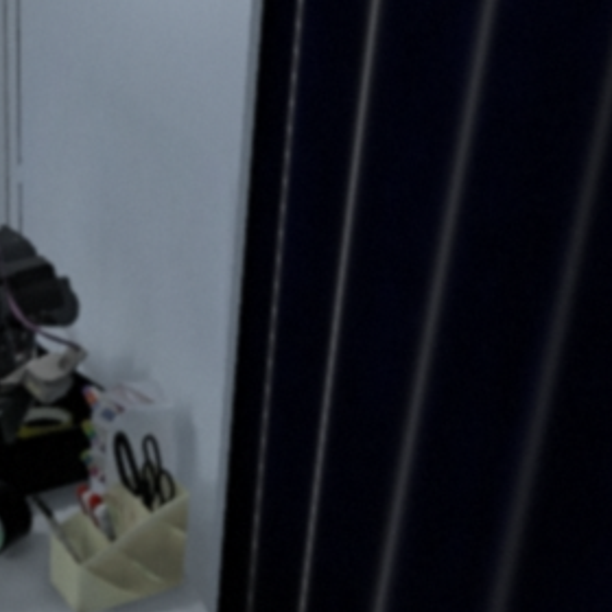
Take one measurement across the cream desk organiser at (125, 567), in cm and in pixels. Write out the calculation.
True size ≈ 17.6 cm
Edge pixels: (50, 565), (187, 521)
Size in the image = sqrt((187 - 50)^2 + (565 - 521)^2) = 144 px
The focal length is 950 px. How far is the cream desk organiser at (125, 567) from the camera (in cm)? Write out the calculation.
Depth = focal length * true size / size in the image = 950 * 17.6 / 144 = 116.1 cm
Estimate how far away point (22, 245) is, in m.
1.395
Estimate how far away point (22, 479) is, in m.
1.349
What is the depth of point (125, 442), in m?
1.198
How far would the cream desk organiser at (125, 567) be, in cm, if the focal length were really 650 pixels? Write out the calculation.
Depth = focal length * true size / size in the image = 650 * 17.6 / 144 = 79.4 cm
